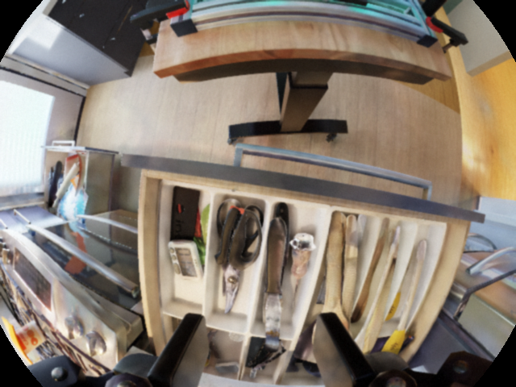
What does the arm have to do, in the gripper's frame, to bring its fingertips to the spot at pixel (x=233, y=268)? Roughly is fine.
Using the gripper's own axes, the move from the fingertips to the spot at pixel (x=233, y=268) is 5 centimetres to the left, 7 centimetres down and 27 centimetres forward.
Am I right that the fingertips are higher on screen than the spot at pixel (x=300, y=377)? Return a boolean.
True.
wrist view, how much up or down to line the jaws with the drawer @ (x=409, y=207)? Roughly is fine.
Just 4 centimetres up.
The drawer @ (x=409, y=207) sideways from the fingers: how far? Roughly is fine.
21 centimetres to the right, more or less.
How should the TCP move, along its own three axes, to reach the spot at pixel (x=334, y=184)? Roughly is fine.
The TCP reaches the spot at pixel (x=334, y=184) after a tool-frame translation of 9 centimetres to the right, 7 centimetres up and 16 centimetres forward.
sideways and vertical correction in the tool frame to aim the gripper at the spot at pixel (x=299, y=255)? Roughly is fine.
To line the gripper up with the spot at pixel (x=299, y=255) in its own frame, it should move 7 centimetres to the right and 4 centimetres down.
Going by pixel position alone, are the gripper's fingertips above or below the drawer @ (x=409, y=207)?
In the photo, the gripper's fingertips are below the drawer @ (x=409, y=207).
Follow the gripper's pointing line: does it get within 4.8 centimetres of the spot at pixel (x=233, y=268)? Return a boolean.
false
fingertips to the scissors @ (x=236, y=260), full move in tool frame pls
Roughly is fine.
Go 4 centimetres to the left, 5 centimetres down and 27 centimetres forward.
